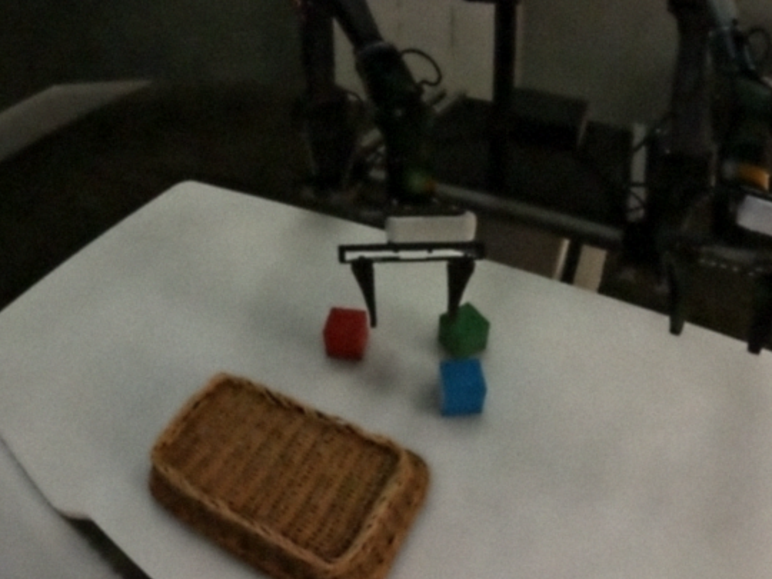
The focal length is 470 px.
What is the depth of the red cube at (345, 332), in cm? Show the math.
Real span ≈ 6.7 cm
Endpoints: (343, 358), (348, 309)
Span in the image = √((348 - 343)² + (358 - 309)²) = 49 px
Distance from the camera = focal length × real span / span in the image = 470 × 6.7 / 49 = 64.3 cm
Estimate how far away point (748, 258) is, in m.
0.314
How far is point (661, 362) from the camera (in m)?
0.545
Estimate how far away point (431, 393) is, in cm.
56.7
